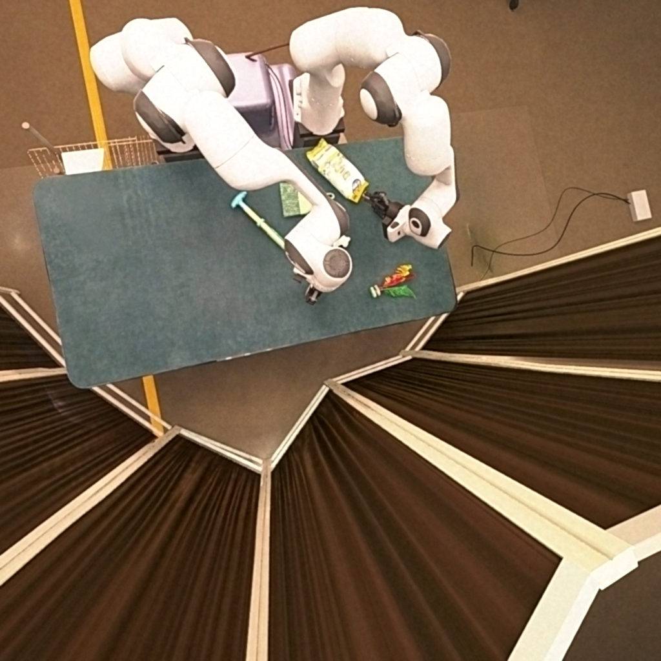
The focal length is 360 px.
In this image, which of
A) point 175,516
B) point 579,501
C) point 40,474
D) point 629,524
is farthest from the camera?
point 175,516

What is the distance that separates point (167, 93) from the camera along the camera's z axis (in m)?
0.70

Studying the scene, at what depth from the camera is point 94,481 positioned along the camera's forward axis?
109.0 centimetres

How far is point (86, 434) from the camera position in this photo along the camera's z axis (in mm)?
1289

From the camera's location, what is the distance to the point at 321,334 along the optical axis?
4.324 feet

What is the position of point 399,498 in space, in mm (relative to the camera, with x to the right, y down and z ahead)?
(125, 305, 659)

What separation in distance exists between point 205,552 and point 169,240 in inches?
38.37

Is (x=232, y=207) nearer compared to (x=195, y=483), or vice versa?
(x=232, y=207)

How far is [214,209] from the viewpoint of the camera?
4.196 ft

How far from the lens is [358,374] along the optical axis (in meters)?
1.88

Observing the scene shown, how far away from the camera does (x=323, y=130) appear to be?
131.6 centimetres

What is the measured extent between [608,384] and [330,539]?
0.67 meters

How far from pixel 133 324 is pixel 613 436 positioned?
1.29 m

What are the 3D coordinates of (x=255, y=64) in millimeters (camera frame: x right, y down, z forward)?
(-268, -950, 1296)

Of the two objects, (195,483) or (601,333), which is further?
(195,483)

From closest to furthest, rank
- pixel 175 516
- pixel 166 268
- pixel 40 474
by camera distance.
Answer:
pixel 40 474
pixel 175 516
pixel 166 268

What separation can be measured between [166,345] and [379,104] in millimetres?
964

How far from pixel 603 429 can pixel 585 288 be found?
26.72 inches

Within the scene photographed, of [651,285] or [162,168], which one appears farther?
[162,168]

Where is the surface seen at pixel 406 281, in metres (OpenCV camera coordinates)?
(0.291, -0.185, 1.380)

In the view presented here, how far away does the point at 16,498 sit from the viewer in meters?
0.85

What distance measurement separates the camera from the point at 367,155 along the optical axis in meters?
1.38

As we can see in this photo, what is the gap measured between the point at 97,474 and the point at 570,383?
4.407ft
